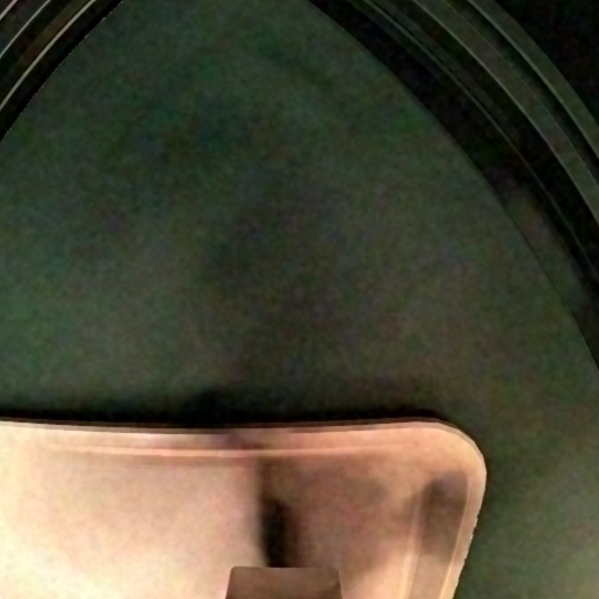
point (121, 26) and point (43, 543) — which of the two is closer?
point (121, 26)

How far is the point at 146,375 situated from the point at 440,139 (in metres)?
0.098

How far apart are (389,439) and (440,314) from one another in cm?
3.5

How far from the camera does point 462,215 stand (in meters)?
0.093

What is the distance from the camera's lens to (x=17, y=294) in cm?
9.3

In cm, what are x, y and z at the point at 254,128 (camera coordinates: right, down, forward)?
(-1.1, -4.2, 8.9)

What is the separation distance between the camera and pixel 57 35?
77mm

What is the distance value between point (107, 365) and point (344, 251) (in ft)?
0.228

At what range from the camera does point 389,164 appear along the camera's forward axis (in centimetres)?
9.1

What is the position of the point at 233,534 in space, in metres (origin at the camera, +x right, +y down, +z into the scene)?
(-0.020, 0.071, 0.103)

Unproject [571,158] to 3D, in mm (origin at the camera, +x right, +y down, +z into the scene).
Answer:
(63, -35, 72)

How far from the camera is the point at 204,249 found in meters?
0.093

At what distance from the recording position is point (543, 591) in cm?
11.4

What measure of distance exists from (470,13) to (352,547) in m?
0.154

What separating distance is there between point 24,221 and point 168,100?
52 millimetres

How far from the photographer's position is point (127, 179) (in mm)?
90

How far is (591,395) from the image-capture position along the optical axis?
0.330ft

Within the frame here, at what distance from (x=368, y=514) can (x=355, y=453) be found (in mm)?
24

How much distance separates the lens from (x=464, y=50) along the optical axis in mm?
69
